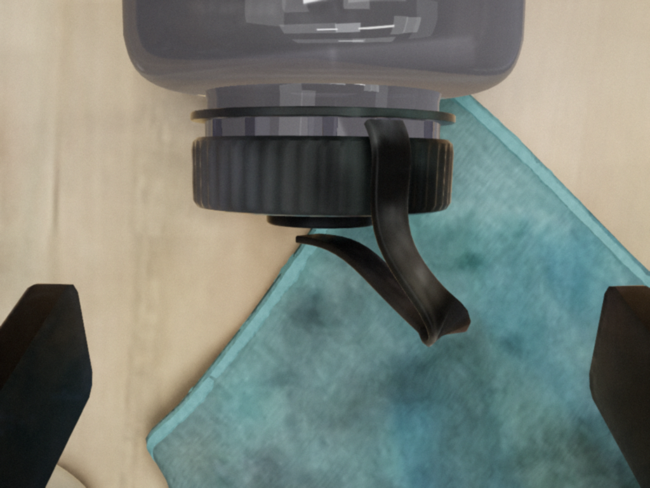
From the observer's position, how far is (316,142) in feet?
0.514

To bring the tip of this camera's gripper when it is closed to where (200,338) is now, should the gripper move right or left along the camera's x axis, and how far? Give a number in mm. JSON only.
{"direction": "left", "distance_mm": 42}

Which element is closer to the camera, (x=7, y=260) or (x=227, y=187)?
(x=227, y=187)

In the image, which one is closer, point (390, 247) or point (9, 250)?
point (390, 247)

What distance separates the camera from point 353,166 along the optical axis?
158 mm

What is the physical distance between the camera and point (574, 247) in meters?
0.234

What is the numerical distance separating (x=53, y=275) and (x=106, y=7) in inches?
3.27

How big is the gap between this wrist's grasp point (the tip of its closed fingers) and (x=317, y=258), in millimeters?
95

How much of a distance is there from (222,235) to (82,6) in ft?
0.263

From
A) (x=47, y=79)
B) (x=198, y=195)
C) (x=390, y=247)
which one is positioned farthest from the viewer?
(x=47, y=79)

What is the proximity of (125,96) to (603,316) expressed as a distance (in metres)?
0.160

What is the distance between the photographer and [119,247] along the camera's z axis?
0.769 ft

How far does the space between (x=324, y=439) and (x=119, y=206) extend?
9.6 centimetres

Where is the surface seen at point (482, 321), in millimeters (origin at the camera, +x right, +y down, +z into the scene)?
(49, 24, 236)

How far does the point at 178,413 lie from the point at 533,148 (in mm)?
136

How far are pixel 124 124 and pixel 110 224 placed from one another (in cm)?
3.1

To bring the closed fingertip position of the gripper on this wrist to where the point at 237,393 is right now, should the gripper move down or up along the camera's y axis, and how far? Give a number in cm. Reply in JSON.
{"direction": "down", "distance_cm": 3.8}

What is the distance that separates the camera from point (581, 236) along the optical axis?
234mm

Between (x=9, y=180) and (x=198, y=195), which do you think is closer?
(x=198, y=195)

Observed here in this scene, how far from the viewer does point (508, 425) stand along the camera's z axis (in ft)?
0.776

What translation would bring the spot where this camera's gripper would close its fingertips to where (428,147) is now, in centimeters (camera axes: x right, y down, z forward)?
(2.0, -3.0, 2.8)

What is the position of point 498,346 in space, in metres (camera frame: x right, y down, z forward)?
(0.054, 0.032, 0.237)

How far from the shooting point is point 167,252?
23.5 cm

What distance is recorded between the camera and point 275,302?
234 millimetres

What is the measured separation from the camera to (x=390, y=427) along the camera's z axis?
0.773 ft

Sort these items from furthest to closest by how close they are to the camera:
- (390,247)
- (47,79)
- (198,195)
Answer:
(47,79), (198,195), (390,247)

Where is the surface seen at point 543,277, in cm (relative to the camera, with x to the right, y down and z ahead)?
(6.8, 1.0, 23.5)
